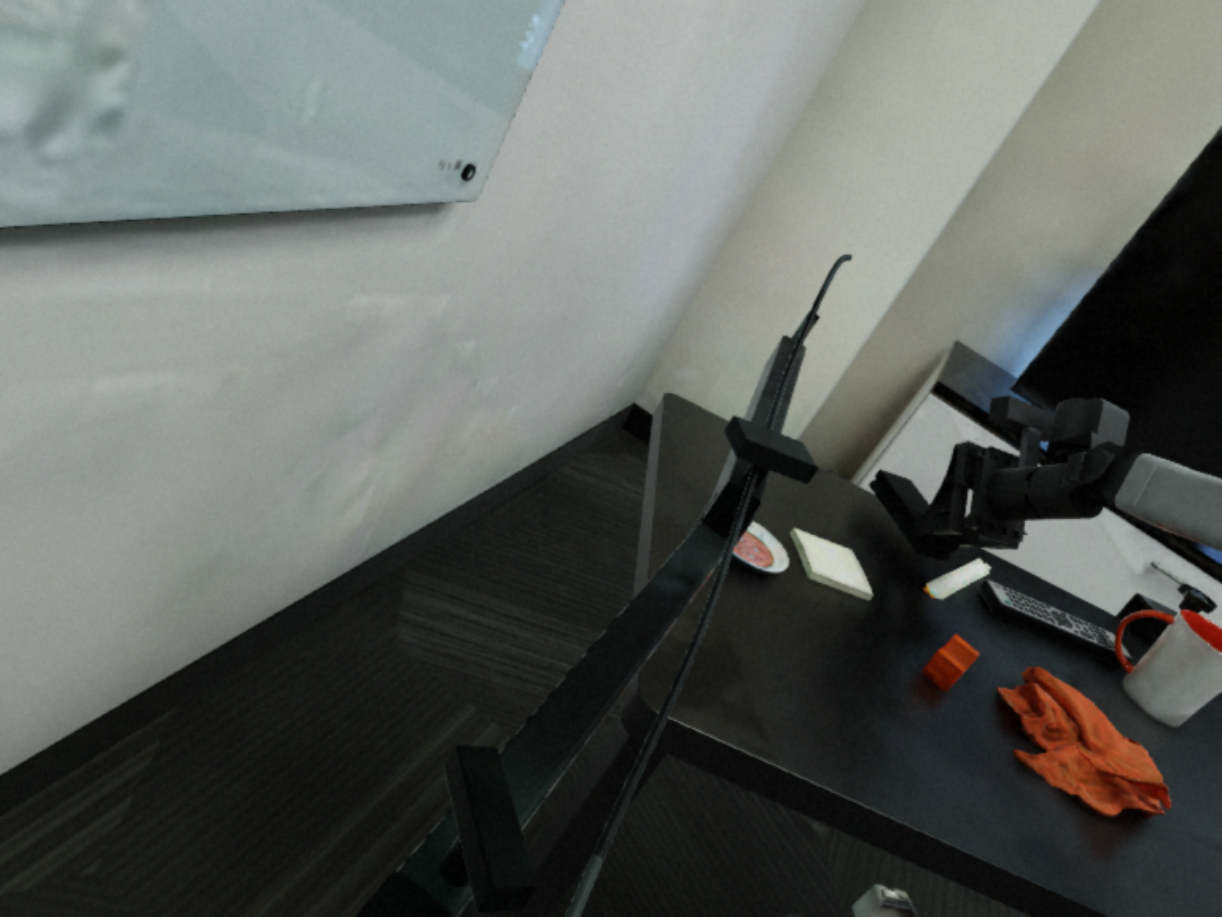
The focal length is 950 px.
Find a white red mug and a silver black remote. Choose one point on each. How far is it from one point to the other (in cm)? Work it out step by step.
White red mug: at (1184, 647), depth ≈ 106.3 cm
Silver black remote: at (996, 600), depth ≈ 111.3 cm
Difference in the image plane ≈ 19.4 cm
Depth difference = 111.3 − 106.3 = 5.0 cm
Total distance = √(difference in the image plane² + depth difference²) = √(19.4² + 5.0²) = 20.0 cm
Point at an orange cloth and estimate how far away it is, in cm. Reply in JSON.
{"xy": [1082, 757], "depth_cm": 89.4}
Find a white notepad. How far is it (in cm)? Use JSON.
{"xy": [815, 554], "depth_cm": 100.3}
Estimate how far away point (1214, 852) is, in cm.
90.5
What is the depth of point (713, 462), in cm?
110.4
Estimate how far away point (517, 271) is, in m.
1.604
